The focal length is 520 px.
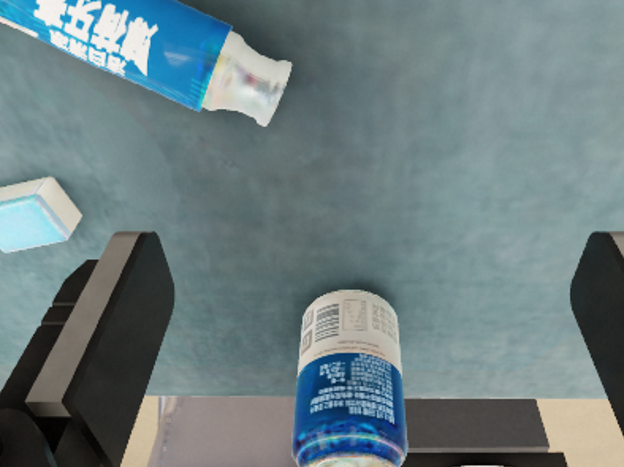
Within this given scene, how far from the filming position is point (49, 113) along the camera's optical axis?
0.917ft

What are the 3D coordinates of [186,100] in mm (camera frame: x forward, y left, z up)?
(228, 54, 58)

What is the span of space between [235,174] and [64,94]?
0.308 feet

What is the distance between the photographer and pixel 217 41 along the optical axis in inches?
8.53

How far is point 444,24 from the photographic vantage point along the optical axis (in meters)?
0.232

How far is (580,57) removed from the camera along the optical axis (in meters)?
0.237

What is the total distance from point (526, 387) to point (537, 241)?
167 mm

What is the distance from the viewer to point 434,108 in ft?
0.857

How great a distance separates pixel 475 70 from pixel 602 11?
6.1 cm

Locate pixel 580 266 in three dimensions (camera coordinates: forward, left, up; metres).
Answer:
(0.104, -0.055, -0.007)

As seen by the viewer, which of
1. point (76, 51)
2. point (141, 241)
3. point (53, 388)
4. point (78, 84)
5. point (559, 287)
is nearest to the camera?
point (53, 388)

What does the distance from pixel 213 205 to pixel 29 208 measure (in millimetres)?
95

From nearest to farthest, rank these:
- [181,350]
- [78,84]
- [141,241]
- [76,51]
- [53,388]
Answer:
1. [53,388]
2. [141,241]
3. [76,51]
4. [78,84]
5. [181,350]

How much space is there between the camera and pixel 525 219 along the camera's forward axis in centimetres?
30.7

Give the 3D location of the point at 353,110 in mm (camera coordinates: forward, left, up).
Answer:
(265, -22, 64)

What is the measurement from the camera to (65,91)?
27.0cm

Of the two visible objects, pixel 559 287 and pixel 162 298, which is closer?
pixel 162 298

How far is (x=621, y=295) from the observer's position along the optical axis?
0.088m

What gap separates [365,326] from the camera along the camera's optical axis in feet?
1.072

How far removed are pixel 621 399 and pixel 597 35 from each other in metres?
0.202

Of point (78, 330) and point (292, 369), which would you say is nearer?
point (78, 330)

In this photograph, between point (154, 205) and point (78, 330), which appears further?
point (154, 205)

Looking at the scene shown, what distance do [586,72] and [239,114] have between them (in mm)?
175
